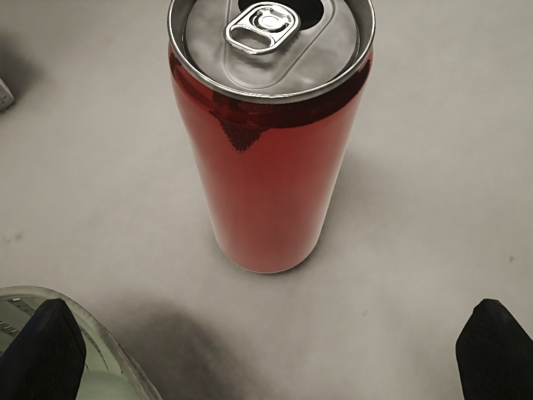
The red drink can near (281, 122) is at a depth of 4.4 in.
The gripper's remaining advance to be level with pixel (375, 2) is 10.8 in.
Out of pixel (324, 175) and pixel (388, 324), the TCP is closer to pixel (324, 175).
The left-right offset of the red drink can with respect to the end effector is 0.1 in to the right.
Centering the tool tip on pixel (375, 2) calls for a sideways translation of 3.1 in to the right.
